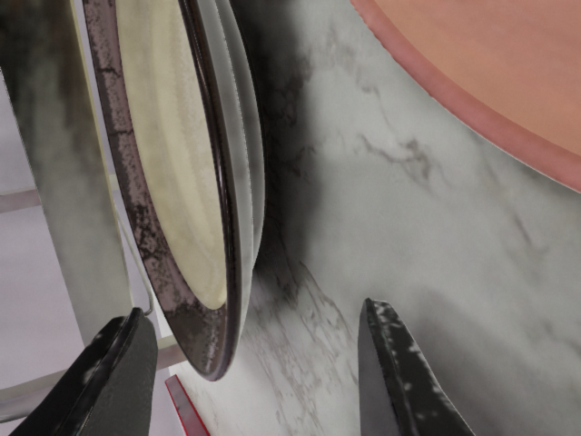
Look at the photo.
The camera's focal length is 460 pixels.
- Which of these two is further from the camera: the cream plate at (193,113), the spot at (61,13)?
- The cream plate at (193,113).
- Now find how far the silver metal dish rack at (83,181) is from the spot at (61,13).
- 7.2 centimetres.
- Has the spot at (21,51) got more than 41 centimetres of space between it and the camera?
- Nope.
- What's the distance to the silver metal dish rack at (83,181) from the camera position?
- 21.1 centimetres.
- What's the z-distance of the spot at (427,24) from the camera?
- 7.0 centimetres.
- the depth at the spot at (533,195)?
- 7.4 centimetres.
- What's the camera's distance to the spot at (357,66)?
- 10.7 centimetres.
- the camera and the spot at (310,246) more than 9 centimetres apart?
- Yep.
